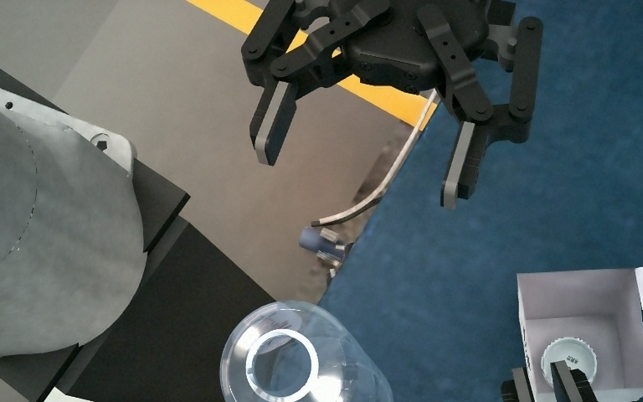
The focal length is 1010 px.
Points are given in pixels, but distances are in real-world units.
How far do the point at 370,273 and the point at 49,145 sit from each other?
0.216 m

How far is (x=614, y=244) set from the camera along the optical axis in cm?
63.8

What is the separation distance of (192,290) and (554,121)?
0.966ft

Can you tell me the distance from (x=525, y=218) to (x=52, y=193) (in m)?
0.294

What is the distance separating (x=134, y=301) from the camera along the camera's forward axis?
0.684m

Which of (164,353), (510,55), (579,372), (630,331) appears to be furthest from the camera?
(164,353)

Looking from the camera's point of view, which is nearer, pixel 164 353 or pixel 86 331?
pixel 86 331

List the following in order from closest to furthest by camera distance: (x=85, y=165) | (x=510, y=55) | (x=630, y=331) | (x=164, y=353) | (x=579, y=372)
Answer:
(x=579, y=372) → (x=510, y=55) → (x=630, y=331) → (x=85, y=165) → (x=164, y=353)

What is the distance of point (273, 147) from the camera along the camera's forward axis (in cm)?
49.5

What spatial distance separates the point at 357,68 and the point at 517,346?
0.732ft

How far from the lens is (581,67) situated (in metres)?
0.674

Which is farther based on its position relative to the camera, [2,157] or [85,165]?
[85,165]

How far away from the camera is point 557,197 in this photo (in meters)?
0.652

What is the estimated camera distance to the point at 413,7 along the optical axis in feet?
1.686

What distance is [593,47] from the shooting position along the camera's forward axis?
67.6 centimetres

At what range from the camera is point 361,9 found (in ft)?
1.660

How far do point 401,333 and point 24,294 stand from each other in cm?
23.2

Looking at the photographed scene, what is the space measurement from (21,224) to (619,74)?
0.390 meters

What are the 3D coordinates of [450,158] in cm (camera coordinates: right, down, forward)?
(6.0, -2.0, 47.1)

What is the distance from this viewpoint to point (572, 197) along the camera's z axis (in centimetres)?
65.1

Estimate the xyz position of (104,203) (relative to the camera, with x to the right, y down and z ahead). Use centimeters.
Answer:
(-13.7, 0.2, 64.1)

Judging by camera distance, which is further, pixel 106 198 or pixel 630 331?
pixel 106 198

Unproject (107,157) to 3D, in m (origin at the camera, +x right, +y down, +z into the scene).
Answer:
(-0.140, -0.028, 0.662)
